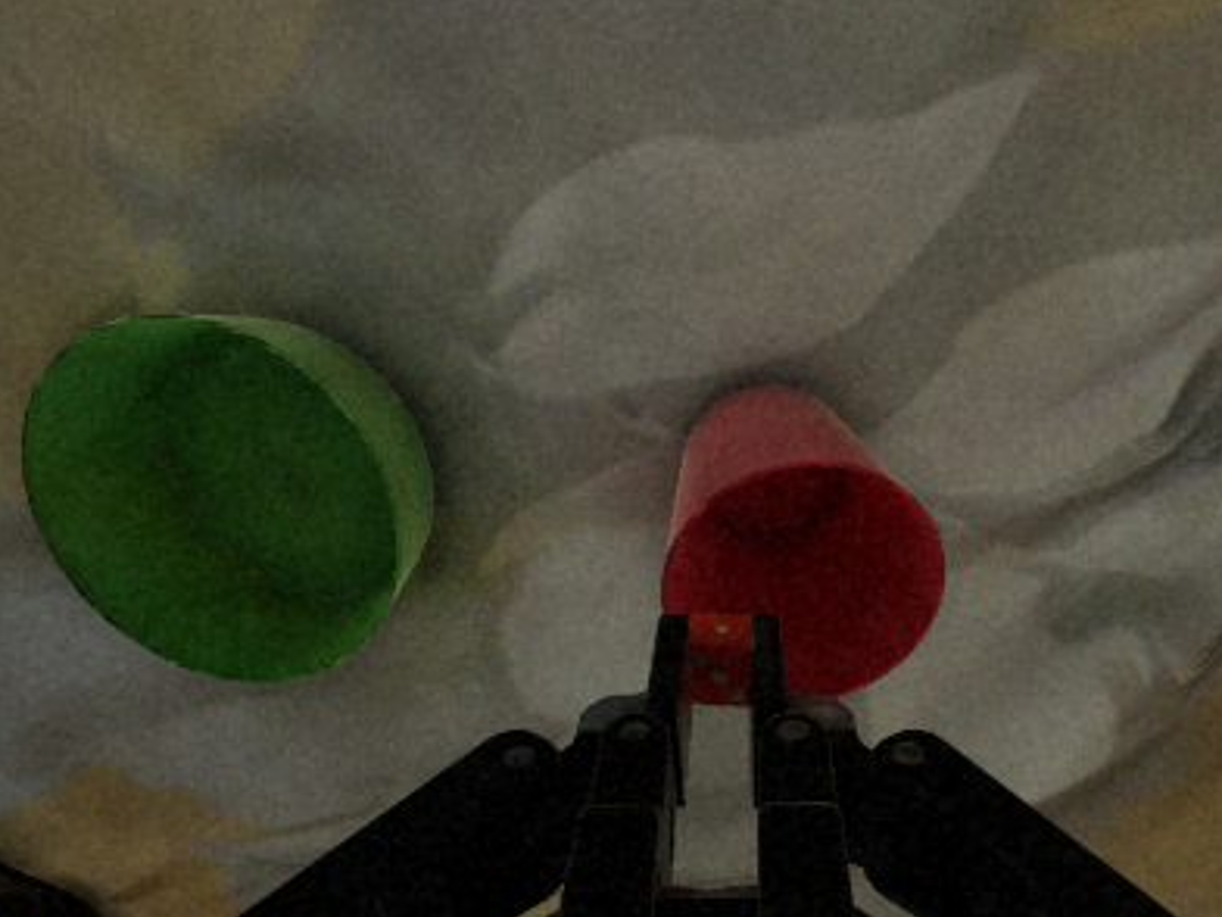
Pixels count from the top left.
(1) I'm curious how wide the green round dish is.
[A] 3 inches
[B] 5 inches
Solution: B
